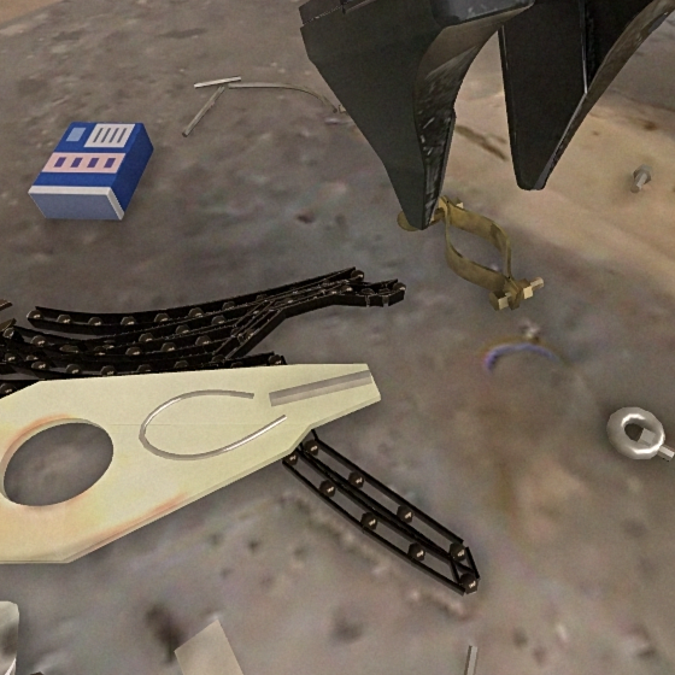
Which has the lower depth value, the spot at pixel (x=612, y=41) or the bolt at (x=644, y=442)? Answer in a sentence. It's the spot at pixel (x=612, y=41).
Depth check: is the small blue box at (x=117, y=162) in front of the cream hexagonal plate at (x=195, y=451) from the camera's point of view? no
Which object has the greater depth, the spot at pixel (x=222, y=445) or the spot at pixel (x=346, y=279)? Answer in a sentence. The spot at pixel (x=346, y=279) is the farther one.
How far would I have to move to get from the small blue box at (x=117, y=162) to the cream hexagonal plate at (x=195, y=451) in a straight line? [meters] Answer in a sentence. I get 0.164 metres.
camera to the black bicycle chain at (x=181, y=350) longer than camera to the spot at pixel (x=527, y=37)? yes
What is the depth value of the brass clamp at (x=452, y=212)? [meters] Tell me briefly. Looks like 0.262 metres.
